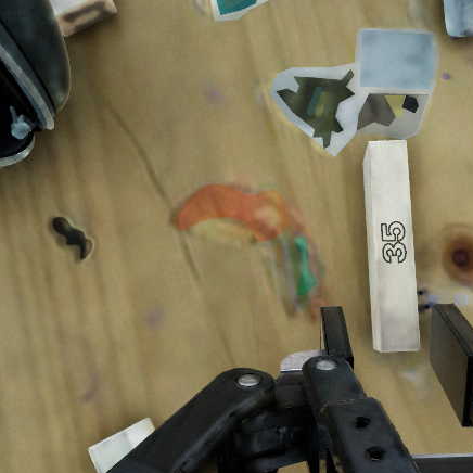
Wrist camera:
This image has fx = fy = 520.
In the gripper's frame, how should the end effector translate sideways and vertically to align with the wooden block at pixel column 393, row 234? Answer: Right 0.5 cm and up 2.8 cm.
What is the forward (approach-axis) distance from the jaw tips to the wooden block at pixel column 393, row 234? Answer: 2.1 cm.
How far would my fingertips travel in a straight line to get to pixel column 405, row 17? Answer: 13.6 cm.
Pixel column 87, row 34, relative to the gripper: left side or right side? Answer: Left.
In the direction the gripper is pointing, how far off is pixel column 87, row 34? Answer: 8.6 cm.
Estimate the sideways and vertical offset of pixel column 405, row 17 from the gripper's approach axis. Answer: Right 1.8 cm and up 10.7 cm.
